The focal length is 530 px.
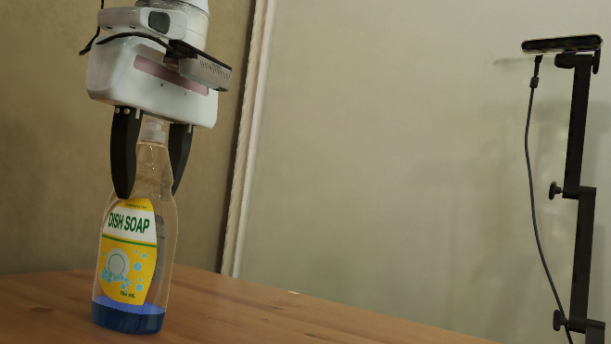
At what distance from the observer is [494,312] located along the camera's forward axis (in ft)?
3.460

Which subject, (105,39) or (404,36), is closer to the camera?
(105,39)

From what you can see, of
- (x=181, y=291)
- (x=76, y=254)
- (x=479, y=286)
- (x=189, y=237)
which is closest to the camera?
(x=181, y=291)

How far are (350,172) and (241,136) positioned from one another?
0.319 m

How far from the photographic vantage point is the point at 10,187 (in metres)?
0.826

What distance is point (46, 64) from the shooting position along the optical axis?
86.2 cm

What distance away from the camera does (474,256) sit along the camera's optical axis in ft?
3.549

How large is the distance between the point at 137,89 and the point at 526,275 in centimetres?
82.4

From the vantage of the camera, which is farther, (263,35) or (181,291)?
(263,35)

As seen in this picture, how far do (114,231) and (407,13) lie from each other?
85.7 cm

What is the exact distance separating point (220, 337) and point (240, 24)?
0.956 metres

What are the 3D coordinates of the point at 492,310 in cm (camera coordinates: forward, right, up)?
(105.7, 37.0, -27.4)

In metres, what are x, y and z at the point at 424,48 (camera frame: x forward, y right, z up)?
(1.169, 0.261, 0.271)

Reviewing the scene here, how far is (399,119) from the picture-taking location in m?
1.180

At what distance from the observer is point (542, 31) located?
1.060m

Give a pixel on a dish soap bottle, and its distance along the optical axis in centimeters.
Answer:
(125, 305), 58.3 centimeters

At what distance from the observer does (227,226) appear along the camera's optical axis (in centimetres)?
135.7

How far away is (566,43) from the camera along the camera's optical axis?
887 mm
